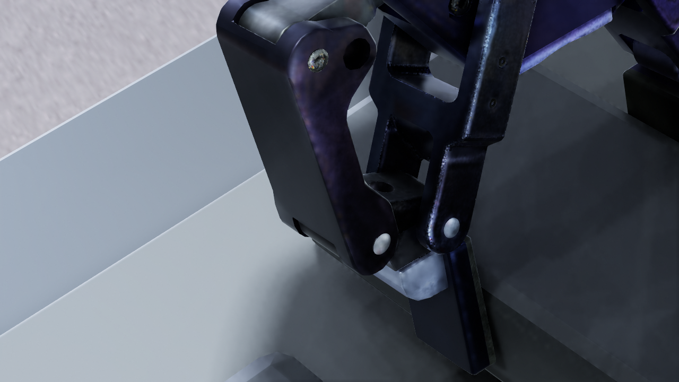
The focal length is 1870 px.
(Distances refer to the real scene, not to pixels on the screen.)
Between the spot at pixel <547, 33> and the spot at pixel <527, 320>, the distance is 6.2 centimeters.
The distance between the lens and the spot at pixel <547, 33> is 39.5 centimeters.
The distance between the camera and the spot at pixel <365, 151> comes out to 45.3 centimeters.
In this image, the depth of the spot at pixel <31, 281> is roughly 54.6 centimeters.
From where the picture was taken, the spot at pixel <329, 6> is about 36.1 centimeters away.
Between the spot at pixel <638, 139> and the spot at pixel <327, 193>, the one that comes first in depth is the spot at pixel <327, 193>.
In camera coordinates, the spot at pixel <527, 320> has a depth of 40.5 centimeters.
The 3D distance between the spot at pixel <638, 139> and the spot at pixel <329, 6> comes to 10.8 centimeters.
